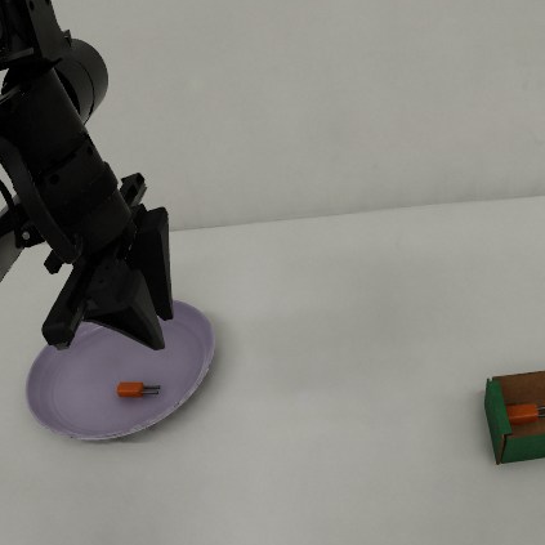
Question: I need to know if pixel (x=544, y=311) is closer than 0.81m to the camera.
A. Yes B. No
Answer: A. Yes

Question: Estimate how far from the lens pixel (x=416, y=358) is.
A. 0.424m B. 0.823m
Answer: A. 0.424m

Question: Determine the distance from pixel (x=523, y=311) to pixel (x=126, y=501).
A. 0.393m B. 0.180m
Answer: A. 0.393m

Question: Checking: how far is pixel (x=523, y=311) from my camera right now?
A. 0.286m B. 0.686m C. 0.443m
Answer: C. 0.443m

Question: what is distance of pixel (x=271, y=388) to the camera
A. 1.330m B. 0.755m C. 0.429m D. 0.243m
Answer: C. 0.429m

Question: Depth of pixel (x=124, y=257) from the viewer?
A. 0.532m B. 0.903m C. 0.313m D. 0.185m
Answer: C. 0.313m

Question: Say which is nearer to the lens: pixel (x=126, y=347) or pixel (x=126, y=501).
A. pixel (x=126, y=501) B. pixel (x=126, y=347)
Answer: A. pixel (x=126, y=501)

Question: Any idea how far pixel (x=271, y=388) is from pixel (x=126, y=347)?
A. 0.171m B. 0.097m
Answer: A. 0.171m

